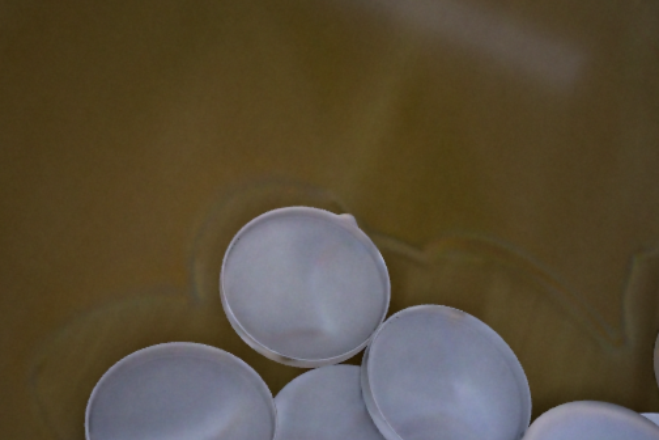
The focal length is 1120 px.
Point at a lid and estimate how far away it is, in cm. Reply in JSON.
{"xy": [196, 396], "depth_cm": 33.1}
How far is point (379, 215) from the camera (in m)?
0.380
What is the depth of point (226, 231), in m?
0.367
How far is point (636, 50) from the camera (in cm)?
43.7
